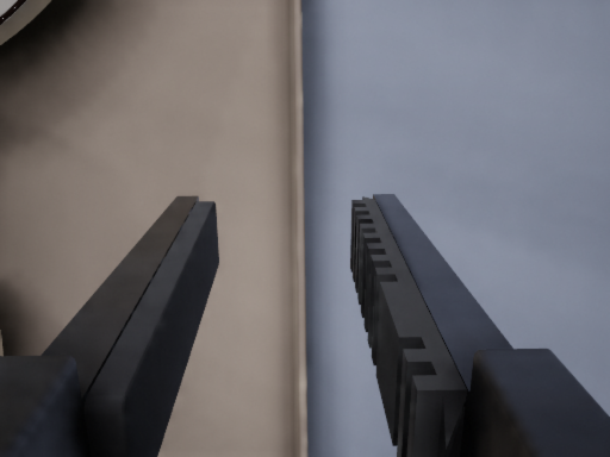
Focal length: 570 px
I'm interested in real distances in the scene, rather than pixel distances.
Measure the straight-line distance from the point at <306, 13> to the point at <62, 202>. Round it. Reply in plain English.

Measured in 3D, the distance from the point at <306, 13> to the point at <62, 202> is 10 centimetres.

Of the two, the point at <297, 136> and the point at <54, 123>, which one is farther back? Reply in plain English.

When the point at <297, 136> and the point at <54, 123> are compared by camera distance, the farther is the point at <54, 123>.

distance the point at <44, 202> and the point at <271, 260>
Round it. Reply in plain English.

The distance separating the point at <44, 202> and the point at <271, 260> is roughly 8 centimetres.

what is distance of the point at <306, 13> to the camera
Round it. Reply in plain English.

Seen from the camera, the point at <306, 13> lies at a depth of 17 centimetres.

